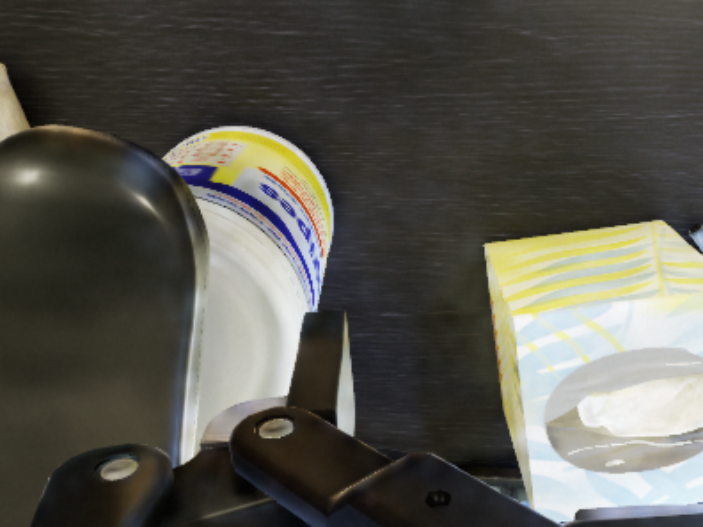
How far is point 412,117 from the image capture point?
1.659ft

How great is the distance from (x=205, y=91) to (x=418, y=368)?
0.211m

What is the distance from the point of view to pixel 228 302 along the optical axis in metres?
0.324

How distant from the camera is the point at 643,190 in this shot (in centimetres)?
51.4

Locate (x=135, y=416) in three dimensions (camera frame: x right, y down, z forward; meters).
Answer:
(-0.067, 0.048, 0.284)

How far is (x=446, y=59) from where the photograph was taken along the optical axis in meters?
0.496

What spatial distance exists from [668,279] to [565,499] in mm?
120

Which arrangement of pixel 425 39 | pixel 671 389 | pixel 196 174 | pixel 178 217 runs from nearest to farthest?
1. pixel 178 217
2. pixel 196 174
3. pixel 671 389
4. pixel 425 39

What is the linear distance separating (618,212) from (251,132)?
22.2 cm

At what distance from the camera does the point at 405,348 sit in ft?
1.797

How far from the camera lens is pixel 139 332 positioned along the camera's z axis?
0.906 ft

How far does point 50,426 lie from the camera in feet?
0.931

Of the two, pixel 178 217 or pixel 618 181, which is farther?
pixel 618 181

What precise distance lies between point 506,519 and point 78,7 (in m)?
0.471

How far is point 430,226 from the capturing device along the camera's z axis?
0.524 metres

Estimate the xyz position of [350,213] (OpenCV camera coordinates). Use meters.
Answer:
(0.000, -0.030, 0.523)

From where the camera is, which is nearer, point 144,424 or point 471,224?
point 144,424
